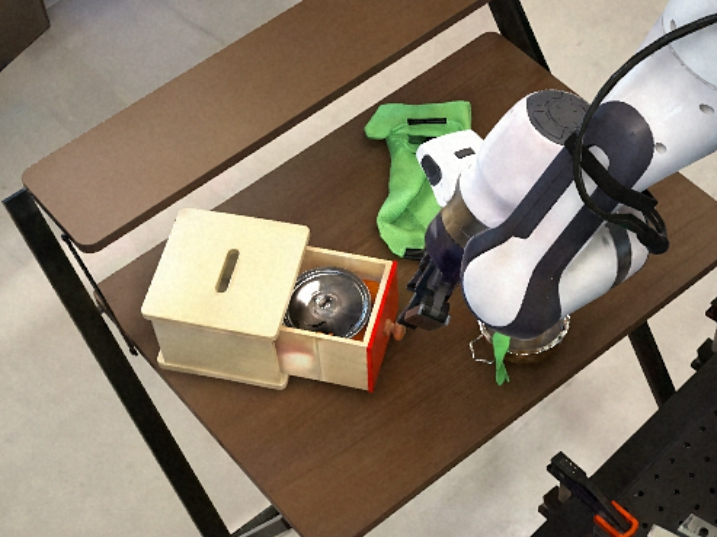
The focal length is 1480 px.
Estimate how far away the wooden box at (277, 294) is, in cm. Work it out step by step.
Actual size ≈ 18.0 cm
Opposite edges: (261, 386), (290, 224)
Size in the image = √((290 − 261)² + (386 − 224)²) = 165 px
Distance from the camera = focal length × actual size / size in the image = 1480 × 18.0 / 165 = 161.5 cm
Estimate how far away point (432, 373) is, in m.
1.62
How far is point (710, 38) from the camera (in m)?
1.05
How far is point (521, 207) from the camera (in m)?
1.20
